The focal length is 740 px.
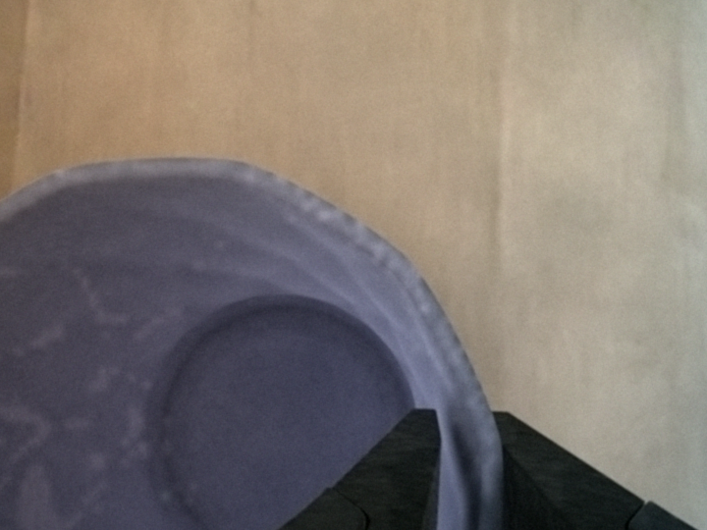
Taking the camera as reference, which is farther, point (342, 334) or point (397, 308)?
point (342, 334)

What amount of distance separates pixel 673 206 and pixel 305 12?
116 mm

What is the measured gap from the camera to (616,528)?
0.067 meters

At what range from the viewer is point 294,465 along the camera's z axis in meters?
0.181

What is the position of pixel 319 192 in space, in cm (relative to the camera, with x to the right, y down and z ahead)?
(-0.9, -2.0, 20.7)

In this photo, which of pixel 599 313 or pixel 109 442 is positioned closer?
pixel 109 442

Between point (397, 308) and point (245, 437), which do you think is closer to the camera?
point (397, 308)

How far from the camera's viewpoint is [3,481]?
12.4 centimetres

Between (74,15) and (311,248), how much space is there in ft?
0.491

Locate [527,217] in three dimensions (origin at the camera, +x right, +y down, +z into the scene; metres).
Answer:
(0.047, -0.013, 0.200)

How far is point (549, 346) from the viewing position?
195 millimetres

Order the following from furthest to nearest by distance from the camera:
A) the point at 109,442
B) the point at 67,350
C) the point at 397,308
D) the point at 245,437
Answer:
the point at 245,437
the point at 109,442
the point at 67,350
the point at 397,308

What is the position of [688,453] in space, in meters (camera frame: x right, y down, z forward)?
(0.086, 0.048, 0.187)

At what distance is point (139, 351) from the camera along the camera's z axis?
16.3 centimetres

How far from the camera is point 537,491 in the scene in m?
0.076

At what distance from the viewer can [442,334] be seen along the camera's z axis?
0.087 metres

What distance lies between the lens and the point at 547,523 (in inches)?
2.87

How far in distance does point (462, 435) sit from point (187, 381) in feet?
0.346

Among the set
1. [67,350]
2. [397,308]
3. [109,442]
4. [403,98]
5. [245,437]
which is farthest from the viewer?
[403,98]

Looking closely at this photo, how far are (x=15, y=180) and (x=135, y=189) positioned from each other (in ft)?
0.459

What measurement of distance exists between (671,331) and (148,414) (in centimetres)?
13.5

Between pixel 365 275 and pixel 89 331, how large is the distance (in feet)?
0.207

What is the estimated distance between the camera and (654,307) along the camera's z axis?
194 mm
